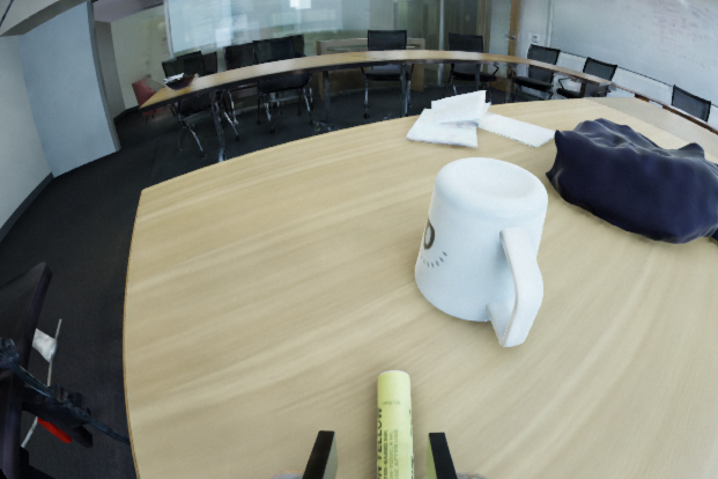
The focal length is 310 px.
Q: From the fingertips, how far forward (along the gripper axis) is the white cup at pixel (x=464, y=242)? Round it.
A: Roughly 0.07 meters
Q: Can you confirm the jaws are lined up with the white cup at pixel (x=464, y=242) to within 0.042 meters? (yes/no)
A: No
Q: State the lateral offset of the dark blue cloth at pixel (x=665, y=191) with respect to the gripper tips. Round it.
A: 0.34 meters to the right
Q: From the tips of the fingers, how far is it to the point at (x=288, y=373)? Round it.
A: Roughly 0.09 meters
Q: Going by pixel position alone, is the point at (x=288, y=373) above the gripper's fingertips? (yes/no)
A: Yes
